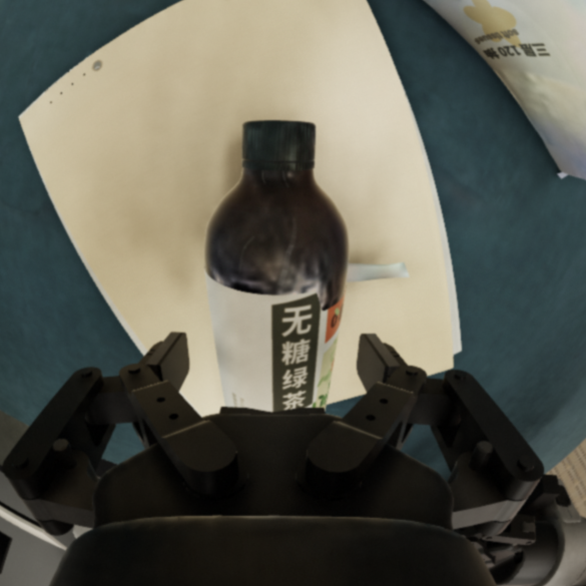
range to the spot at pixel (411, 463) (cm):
6.2
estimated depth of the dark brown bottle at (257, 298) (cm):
11.1
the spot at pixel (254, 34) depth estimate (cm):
11.1
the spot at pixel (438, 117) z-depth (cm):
14.0
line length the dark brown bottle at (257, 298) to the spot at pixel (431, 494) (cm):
8.4
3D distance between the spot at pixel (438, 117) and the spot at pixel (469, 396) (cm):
14.6
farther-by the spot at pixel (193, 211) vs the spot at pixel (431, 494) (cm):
10.5
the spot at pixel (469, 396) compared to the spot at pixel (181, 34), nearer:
spot at pixel (469, 396)
